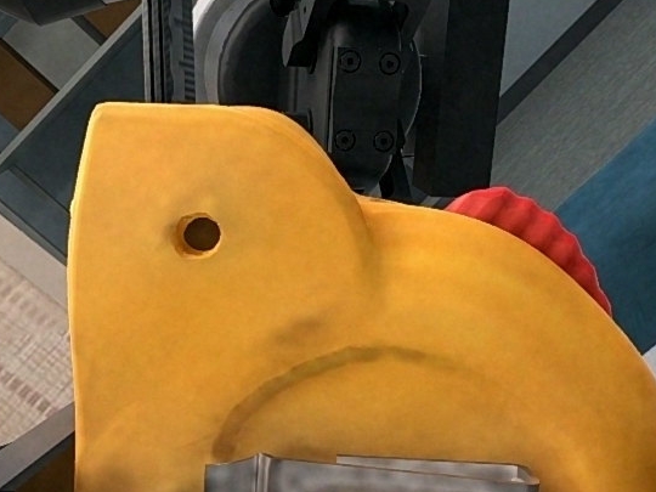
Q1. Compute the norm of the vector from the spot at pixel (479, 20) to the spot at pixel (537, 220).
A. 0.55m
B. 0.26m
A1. B. 0.26m

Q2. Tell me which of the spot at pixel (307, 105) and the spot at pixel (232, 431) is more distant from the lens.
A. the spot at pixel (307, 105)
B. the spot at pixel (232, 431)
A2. A. the spot at pixel (307, 105)

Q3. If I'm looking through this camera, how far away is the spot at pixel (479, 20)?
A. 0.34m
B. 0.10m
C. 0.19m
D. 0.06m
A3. A. 0.34m

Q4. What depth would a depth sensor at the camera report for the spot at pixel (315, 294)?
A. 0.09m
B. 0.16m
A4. A. 0.09m

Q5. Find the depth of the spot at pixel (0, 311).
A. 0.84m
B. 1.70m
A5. A. 0.84m

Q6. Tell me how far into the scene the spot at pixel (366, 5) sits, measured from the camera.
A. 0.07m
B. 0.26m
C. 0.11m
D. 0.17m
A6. B. 0.26m

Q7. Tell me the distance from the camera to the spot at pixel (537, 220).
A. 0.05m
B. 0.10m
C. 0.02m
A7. B. 0.10m

